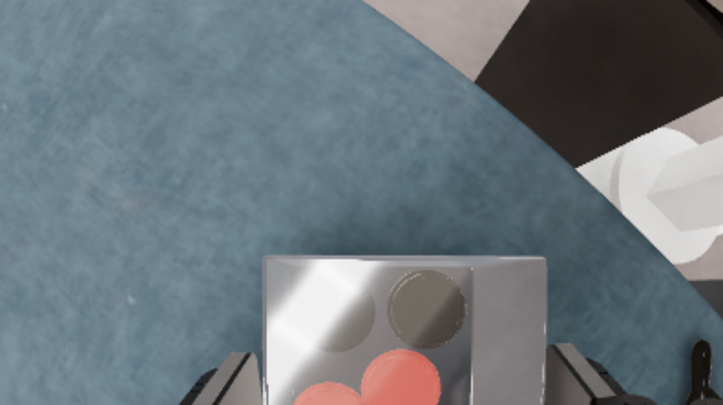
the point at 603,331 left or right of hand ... right
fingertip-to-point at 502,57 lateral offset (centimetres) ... right 10
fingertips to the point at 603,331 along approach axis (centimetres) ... 6
